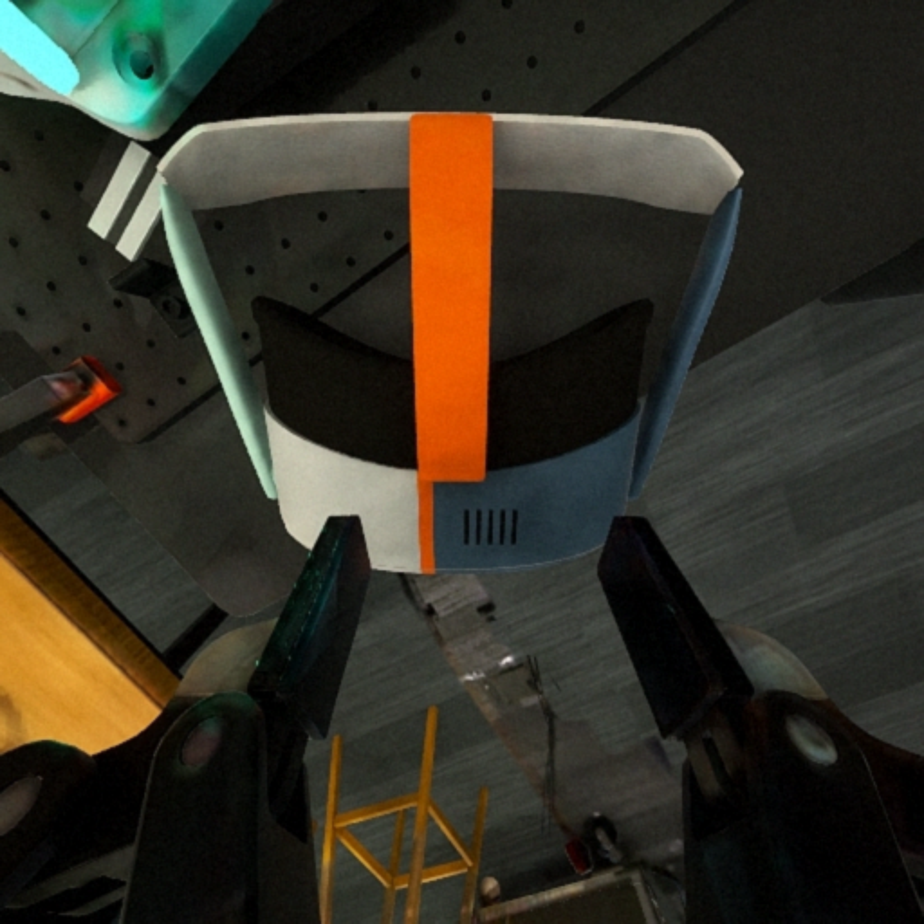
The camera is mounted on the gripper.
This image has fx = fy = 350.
State whether the headset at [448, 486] appears left or right of the gripper.
Options: right | left

left

Do you know how far the fingertips are from point [439, 159]?
Options: 2.5 inches | 4.3 inches

4.3 inches

How far must the end effector move forward until its tips are level with the headset?
Options: 1.2 inches | 0.9 inches | 1.7 inches | 2.5 inches

1.7 inches

Distance the end effector must still advance to come level with point [271, 394]?
Options: 4.1 inches | 2.8 inches

2.8 inches

How far forward, along the gripper's axis, is point [300, 123] from the tips of the jaws?
Options: 6.2 inches | 3.2 inches

3.2 inches

